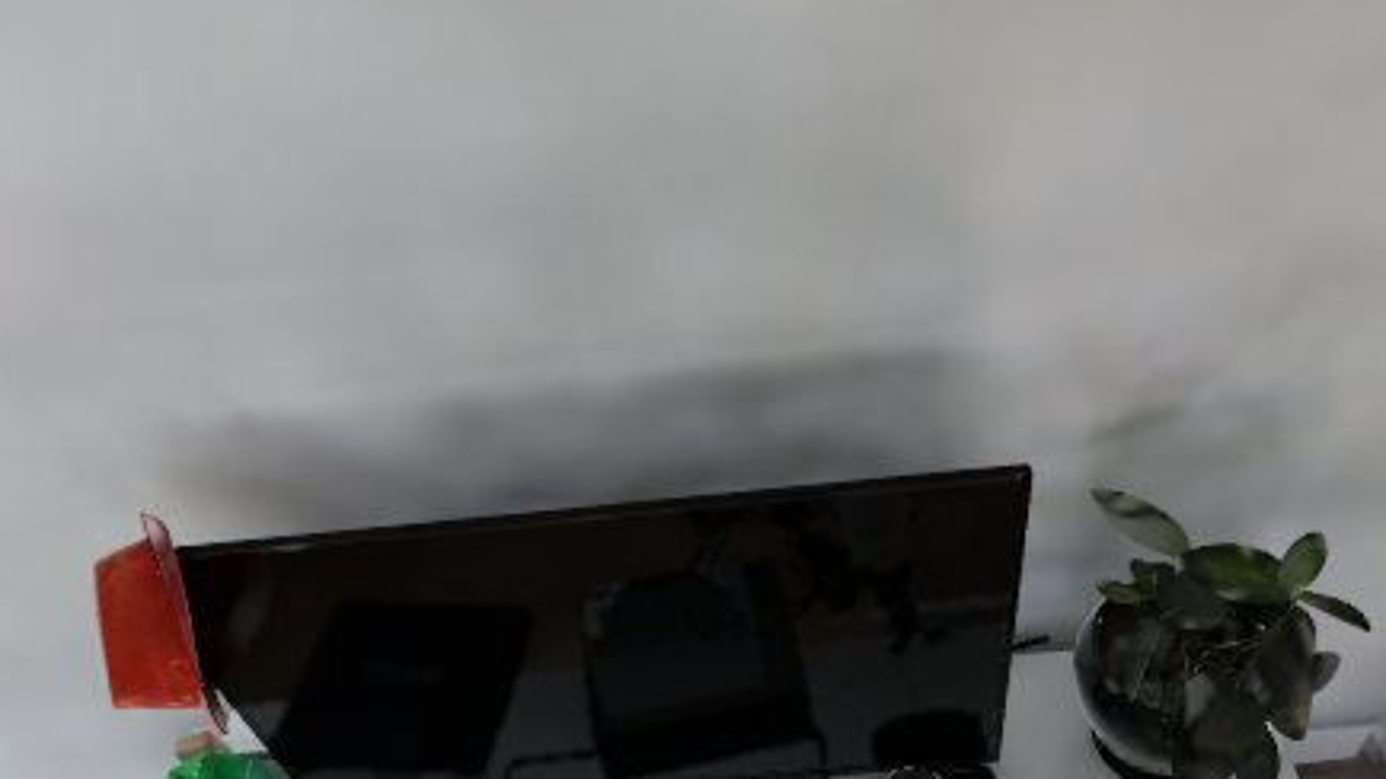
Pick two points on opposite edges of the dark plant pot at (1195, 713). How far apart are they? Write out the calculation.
True span ≈ 29.9 cm
Edge pixels: (1079, 632), (1325, 684)
Span in the image = √((1325 − 1079)² + (684 − 632)²) = 251 px
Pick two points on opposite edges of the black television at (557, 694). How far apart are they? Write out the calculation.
True span ≈ 94.5 cm
Edge pixels: (249, 724), (1011, 650)
Span in the image = √((1011 − 249)² + (724 − 650)²) = 766 px
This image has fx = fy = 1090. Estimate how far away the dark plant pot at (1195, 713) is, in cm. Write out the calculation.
Depth = focal length × true span ÷ span in the image = 1090 × 29.9 ÷ 251 = 129.8 cm
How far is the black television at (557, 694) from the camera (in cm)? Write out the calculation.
Depth = focal length × true span ÷ span in the image = 1090 × 94.5 ÷ 766 = 134.5 cm
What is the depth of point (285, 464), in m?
1.310
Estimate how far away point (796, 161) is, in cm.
106.4
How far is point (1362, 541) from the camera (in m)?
1.611
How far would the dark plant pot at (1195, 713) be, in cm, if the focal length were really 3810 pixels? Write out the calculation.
Depth = focal length × true span ÷ span in the image = 3810 × 29.9 ÷ 251 = 453.9 cm
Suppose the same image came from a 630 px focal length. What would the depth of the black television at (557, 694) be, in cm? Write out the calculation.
Depth = focal length × true span ÷ span in the image = 630 × 94.5 ÷ 766 = 77.7 cm
